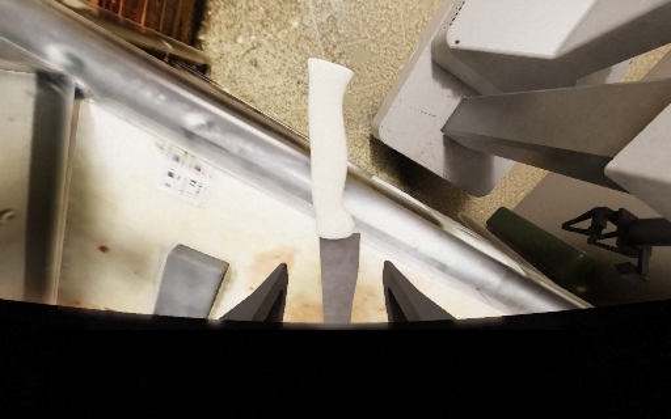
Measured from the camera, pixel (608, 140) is 12.1 inches away.
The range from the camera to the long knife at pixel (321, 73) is 5.5 inches.
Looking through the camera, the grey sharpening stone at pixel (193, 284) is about 8.1 inches away.
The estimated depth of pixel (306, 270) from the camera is 8.6 inches.
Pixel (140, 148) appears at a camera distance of 6.8 inches.
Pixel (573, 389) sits 0.7 inches from the camera.
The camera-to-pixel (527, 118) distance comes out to 17.7 inches.
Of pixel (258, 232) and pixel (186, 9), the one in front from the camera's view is pixel (258, 232).
